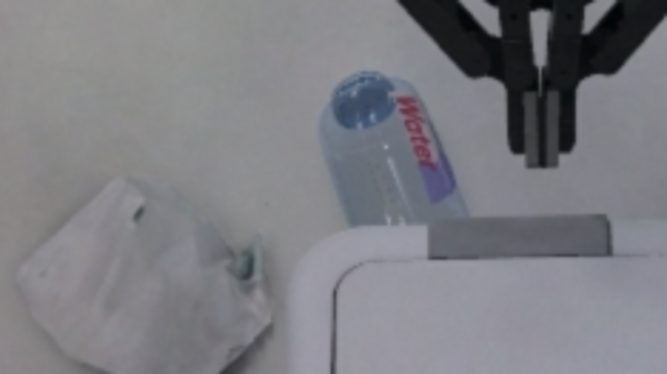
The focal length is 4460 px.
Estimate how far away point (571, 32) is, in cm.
179.2
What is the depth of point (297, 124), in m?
2.307
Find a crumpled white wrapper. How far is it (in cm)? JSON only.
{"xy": [166, 272], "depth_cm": 220.0}
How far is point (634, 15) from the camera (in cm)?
179.7
